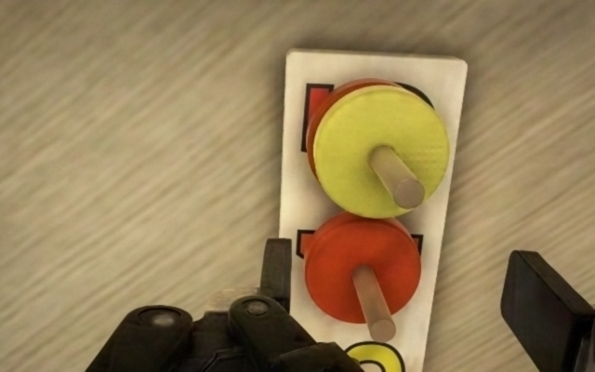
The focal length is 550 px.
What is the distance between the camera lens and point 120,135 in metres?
0.180

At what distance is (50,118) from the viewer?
17.8 centimetres

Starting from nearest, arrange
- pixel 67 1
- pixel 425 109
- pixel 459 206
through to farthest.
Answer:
pixel 425 109, pixel 67 1, pixel 459 206

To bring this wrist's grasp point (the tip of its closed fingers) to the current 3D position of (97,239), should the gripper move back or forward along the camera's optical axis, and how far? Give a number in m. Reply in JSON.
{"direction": "forward", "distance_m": 0.023}

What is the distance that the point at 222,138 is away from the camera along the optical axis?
0.181 m

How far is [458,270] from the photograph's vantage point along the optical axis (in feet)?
0.652

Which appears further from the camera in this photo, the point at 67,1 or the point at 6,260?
the point at 6,260

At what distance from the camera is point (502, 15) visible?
0.558 ft

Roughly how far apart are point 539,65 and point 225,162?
105 millimetres

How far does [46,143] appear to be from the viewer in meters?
0.181

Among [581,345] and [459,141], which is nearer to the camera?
[581,345]

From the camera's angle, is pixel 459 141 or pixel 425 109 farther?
pixel 459 141

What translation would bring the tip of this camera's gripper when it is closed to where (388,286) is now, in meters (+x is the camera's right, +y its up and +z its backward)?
(-0.001, -0.008, -0.005)

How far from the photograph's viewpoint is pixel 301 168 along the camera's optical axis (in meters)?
0.172

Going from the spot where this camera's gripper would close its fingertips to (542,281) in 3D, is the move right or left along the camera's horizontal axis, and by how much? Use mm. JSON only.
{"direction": "right", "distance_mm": 33}

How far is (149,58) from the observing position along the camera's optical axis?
17.2cm

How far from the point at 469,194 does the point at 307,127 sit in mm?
63

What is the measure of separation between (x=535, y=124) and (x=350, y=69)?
0.067 metres

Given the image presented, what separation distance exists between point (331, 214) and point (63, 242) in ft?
0.307

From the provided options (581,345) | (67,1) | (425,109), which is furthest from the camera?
(67,1)

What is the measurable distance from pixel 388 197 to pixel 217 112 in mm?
63

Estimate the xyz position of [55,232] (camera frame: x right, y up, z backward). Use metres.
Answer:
(-0.083, -0.016, -0.191)

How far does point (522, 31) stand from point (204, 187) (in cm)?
11.3

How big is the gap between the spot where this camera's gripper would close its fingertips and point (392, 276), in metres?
0.006

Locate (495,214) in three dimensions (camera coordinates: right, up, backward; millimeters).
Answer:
(68, -10, -192)

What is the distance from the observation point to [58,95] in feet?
0.576

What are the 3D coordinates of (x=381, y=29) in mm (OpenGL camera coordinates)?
(26, 48, -171)
